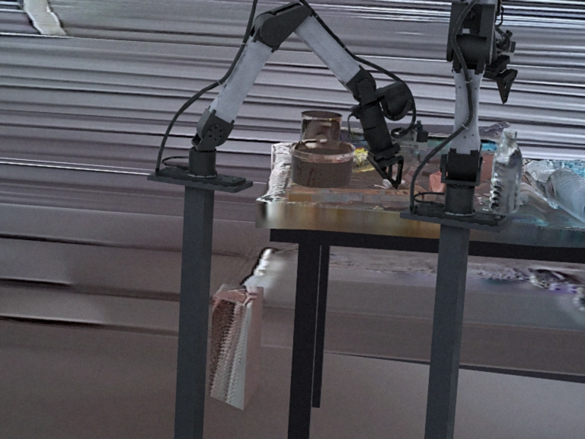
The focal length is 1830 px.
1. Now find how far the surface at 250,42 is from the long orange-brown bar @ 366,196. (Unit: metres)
0.43
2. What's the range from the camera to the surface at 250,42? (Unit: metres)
4.12
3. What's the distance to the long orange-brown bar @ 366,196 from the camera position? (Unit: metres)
4.09
